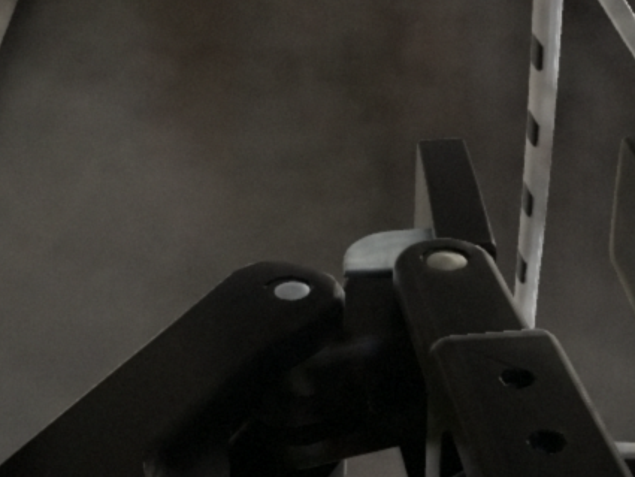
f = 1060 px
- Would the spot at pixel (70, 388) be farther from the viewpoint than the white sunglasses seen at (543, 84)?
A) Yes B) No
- A) Yes
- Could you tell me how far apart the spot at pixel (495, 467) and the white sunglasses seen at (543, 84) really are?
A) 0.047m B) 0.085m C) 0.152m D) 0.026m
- B) 0.085m
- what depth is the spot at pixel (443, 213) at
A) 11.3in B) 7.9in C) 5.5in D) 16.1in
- C) 5.5in
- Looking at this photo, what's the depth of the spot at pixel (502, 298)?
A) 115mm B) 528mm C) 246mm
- A) 115mm
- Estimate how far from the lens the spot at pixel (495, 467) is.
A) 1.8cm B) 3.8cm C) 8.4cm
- C) 8.4cm
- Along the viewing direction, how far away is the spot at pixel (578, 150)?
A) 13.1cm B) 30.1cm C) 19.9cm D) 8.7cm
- C) 19.9cm
